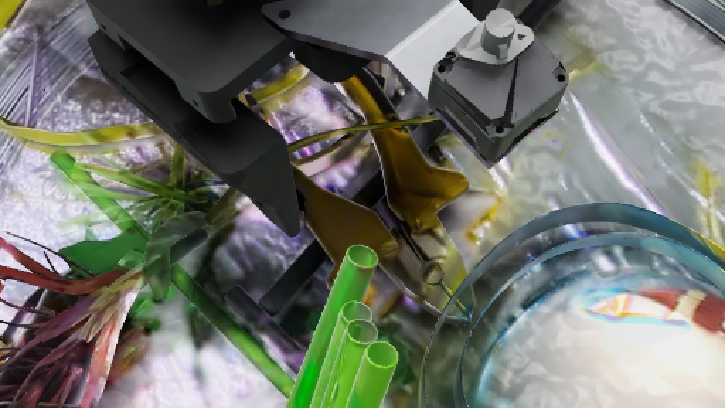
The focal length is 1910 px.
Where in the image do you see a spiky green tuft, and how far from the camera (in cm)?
[180, 207], 63.3 cm

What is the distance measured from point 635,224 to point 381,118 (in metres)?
0.091

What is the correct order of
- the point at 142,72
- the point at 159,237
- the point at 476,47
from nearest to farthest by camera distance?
the point at 476,47 < the point at 142,72 < the point at 159,237

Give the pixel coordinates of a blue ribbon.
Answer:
[619,213]

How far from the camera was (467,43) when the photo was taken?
47.0 cm

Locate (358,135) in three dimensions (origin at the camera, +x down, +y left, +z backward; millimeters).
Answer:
(-23, 1, -646)

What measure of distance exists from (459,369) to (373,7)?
0.478 feet

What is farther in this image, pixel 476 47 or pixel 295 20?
pixel 295 20

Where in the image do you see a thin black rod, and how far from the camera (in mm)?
[289, 276], 626 mm

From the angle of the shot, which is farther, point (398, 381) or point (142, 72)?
point (398, 381)

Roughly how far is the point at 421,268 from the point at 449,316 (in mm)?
18

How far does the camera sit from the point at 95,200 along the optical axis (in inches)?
25.30

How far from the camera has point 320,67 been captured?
0.528 meters

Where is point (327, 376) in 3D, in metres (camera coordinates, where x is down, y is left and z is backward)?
(0.031, 0.006, -0.341)

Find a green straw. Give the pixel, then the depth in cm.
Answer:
(275, 374), 61.4 cm

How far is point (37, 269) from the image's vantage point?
0.578 meters

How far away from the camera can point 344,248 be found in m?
0.619

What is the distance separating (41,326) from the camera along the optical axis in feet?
1.860

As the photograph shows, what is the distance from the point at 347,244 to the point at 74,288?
0.094 metres

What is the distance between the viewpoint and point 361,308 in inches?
13.17

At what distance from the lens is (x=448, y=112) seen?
48.5cm
